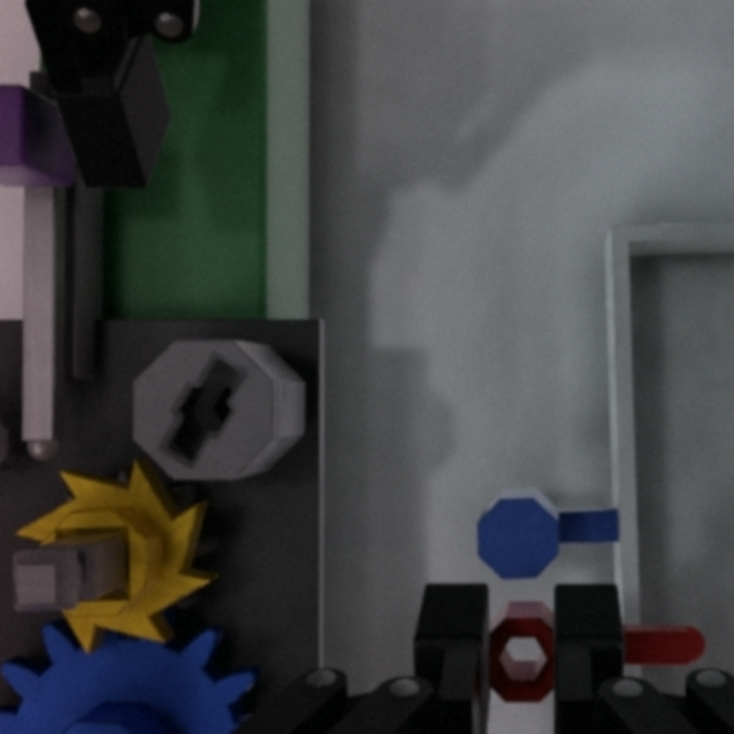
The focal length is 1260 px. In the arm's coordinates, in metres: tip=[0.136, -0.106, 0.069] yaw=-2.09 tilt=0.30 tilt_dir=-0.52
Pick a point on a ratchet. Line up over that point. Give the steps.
Ratchet: at (141, 604)
Spot straight below the gripper: (531, 563)
Gap right in the picture ≈ -0.060 m
Gap up in the picture ≈ 0.002 m
Picture right, in the arm's axes = (cos(yaw), sin(yaw)) = (cos(-2.09), sin(-2.09)) = (-0.496, -0.868)
Picture up, in the arm's axes = (-sin(yaw), cos(yaw)) = (0.868, -0.496)
Move = gap right · picture right + gap up · picture up = -0.060 · (-0.496, -0.868) + 0.002 · (0.868, -0.496) = (0.031, 0.051) m
Target = tip + move = (0.136, -0.106) + (0.031, 0.051) = (0.167, -0.055) m
Distance to move = √(0.031² + 0.051²) = 0.060 m
Lined up before the move (within 0.02 m)? 0.060 ≥ 0.02, so no
